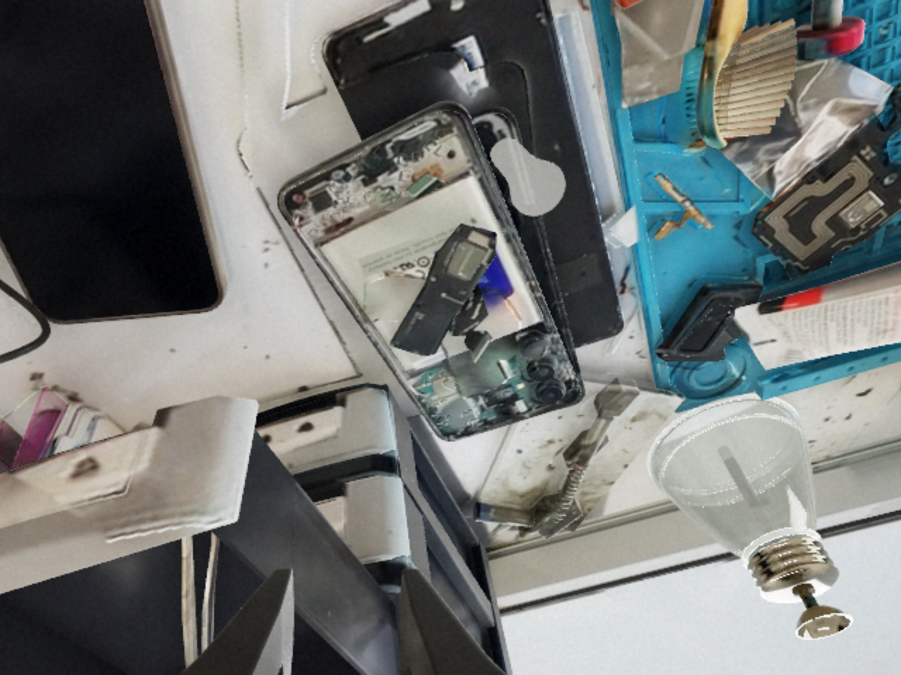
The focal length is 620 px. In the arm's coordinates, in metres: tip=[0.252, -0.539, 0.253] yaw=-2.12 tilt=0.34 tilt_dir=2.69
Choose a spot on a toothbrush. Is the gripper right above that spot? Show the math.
Toothbrush: at (744, 93)
Where the gripper would land: (340, 196)
Offset right in the image ≈ 0.133 m
Offset up in the image ≈ 0.041 m
Image right, in the arm's axes = (cos(yaw), sin(yaw)) = (cos(-2.12), sin(-2.12)) = (-0.522, -0.853)
Image up, in the arm's axes = (-sin(yaw), cos(yaw)) = (0.853, -0.522)
Move = offset right × image right + offset up × image up = 0.133 × (-0.522, -0.853) + 0.041 × (0.853, -0.522) = (-0.034, -0.135) m
New position = tip + move = (0.252, -0.539) + (-0.034, -0.135) = (0.218, -0.674) m
Length of the move = √((-0.034)² + (-0.135)²) = 0.139 m
Lined up (within 0.02 m)? 0.139 ≥ 0.02, so no
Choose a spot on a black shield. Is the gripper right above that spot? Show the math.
Black shield: at (804, 236)
Where the gripper would land: (340, 196)
Offset right in the image ≈ 0.189 m
Offset up in the image ≈ -0.018 m
Image right, in the arm's axes = (cos(yaw), sin(yaw)) = (cos(-2.12), sin(-2.12)) = (-0.522, -0.853)
Image up, in the arm's axes = (-sin(yaw), cos(yaw)) = (0.853, -0.522)
Move = offset right × image right + offset up × image up = 0.189 × (-0.522, -0.853) + (-0.018) × (0.853, -0.522) = (-0.114, -0.152) m
New position = tip + move = (0.252, -0.539) + (-0.114, -0.152) = (0.138, -0.691) m
Length of the move = √((-0.114)² + (-0.152)²) = 0.190 m
Lined up (within 0.02 m)? 0.190 ≥ 0.02, so no
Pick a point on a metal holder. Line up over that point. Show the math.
Metal holder: at (580, 447)
Where the gripper would land: (340, 196)
Offset right in the image ≈ 0.124 m
Offset up in the image ≈ -0.139 m
Image right, in the arm's axes = (cos(yaw), sin(yaw)) = (cos(-2.12), sin(-2.12)) = (-0.522, -0.853)
Image up, in the arm's axes = (-sin(yaw), cos(yaw)) = (0.853, -0.522)
Move = offset right × image right + offset up × image up = 0.124 × (-0.522, -0.853) + (-0.139) × (0.853, -0.522) = (-0.183, -0.033) m
New position = tip + move = (0.252, -0.539) + (-0.183, -0.033) = (0.069, -0.572) m
Length of the move = √((-0.183)² + (-0.033)²) = 0.186 m
Lined up before moving (within 0.02 m)? 0.186 ≥ 0.02, so no
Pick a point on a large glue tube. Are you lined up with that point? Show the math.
Large glue tube: at (839, 312)
Where the gripper would land: (340, 196)
Offset right in the image ≈ 0.211 m
Offset up in the image ≈ -0.047 m
Image right, in the arm's axes = (cos(yaw), sin(yaw)) = (cos(-2.12), sin(-2.12)) = (-0.522, -0.853)
Image up, in the arm's axes = (-sin(yaw), cos(yaw)) = (0.853, -0.522)
Move = offset right × image right + offset up × image up = 0.211 × (-0.522, -0.853) + (-0.047) × (0.853, -0.522) = (-0.150, -0.155) m
New position = tip + move = (0.252, -0.539) + (-0.150, -0.155) = (0.102, -0.694) m
Length of the move = √((-0.150)² + (-0.155)²) = 0.216 m
Lined up (within 0.02 m)? 0.216 ≥ 0.02, so no
